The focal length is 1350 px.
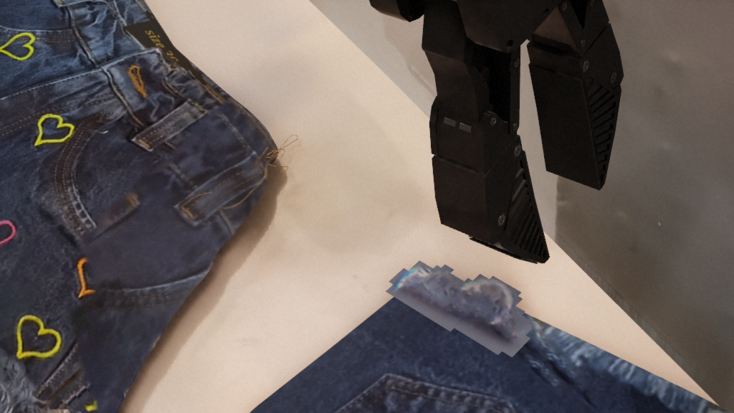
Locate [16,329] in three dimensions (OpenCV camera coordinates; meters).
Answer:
(-0.173, 0.061, 0.669)

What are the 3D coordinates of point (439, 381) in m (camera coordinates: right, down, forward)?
(0.035, 0.083, 0.642)

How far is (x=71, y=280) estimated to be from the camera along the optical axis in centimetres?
68.7

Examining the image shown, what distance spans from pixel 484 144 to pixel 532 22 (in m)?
0.053

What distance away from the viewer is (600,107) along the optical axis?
0.553 metres

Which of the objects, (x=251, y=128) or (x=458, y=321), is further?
(x=251, y=128)

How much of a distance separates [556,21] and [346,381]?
0.221 meters

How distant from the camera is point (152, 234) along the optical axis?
705mm

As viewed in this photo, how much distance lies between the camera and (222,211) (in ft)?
2.341

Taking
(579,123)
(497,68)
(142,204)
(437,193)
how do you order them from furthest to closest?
1. (142,204)
2. (579,123)
3. (437,193)
4. (497,68)

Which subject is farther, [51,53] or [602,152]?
[51,53]

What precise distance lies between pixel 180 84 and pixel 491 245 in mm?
303

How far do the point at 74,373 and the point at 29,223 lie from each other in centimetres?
10.7

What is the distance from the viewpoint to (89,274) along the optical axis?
68.8 cm

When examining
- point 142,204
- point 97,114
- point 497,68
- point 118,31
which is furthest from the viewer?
point 118,31

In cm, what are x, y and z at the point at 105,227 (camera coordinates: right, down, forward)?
(-13.7, 1.1, 71.1)

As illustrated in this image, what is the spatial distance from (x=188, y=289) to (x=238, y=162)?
3.58 inches

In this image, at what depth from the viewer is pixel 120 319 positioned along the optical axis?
0.667 metres

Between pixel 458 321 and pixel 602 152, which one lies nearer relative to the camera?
pixel 602 152

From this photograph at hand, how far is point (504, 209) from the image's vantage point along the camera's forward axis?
0.516 meters

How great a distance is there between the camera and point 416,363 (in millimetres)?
650

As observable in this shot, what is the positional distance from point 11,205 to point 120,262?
8.0cm

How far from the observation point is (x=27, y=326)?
670 mm
